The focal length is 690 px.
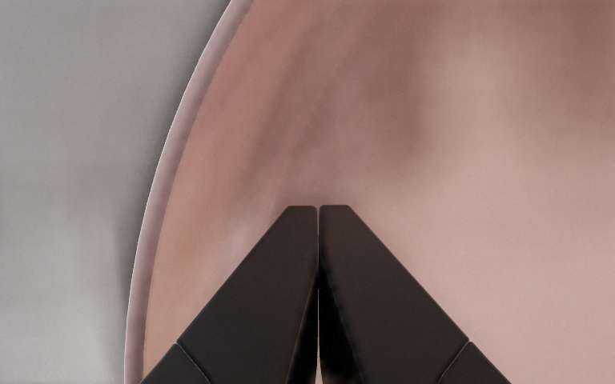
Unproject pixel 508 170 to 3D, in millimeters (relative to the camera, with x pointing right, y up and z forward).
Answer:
(35, 4, 119)

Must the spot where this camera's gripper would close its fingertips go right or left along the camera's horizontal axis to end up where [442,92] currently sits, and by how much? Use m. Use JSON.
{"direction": "right", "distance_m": 0.021}

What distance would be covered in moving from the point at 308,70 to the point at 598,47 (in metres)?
0.052

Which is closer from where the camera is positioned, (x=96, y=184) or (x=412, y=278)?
(x=412, y=278)

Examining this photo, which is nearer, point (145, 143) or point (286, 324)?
point (286, 324)

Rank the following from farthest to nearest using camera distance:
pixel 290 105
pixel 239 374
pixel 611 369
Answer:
pixel 611 369 → pixel 290 105 → pixel 239 374

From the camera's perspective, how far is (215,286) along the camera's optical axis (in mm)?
106

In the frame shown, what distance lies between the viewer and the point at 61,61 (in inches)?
4.25

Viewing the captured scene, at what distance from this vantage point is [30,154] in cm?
10.9

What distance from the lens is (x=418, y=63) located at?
0.374ft

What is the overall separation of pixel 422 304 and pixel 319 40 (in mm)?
52

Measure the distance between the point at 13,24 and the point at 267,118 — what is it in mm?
41

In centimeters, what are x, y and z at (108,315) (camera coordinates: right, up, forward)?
(-3.3, -2.0, 11.4)

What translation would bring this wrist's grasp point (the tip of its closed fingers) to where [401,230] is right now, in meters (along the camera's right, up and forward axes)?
(0.015, 0.000, 0.020)

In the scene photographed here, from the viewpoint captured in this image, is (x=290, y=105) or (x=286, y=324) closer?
(x=286, y=324)

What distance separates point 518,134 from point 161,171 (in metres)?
0.064

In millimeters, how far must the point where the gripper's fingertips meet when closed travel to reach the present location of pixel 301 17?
32

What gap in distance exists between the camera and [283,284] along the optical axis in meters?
0.072

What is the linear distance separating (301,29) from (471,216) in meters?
0.044

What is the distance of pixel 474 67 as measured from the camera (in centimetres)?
11.6

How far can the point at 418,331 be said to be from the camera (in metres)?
0.064

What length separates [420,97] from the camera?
0.377 feet

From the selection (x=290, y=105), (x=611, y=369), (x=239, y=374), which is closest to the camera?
(x=239, y=374)

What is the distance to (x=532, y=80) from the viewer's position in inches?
4.66

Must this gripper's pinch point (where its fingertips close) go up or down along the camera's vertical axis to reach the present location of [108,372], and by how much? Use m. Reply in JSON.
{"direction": "down", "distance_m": 0.024}

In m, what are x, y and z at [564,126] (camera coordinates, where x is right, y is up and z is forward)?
(0.045, 0.011, 0.120)
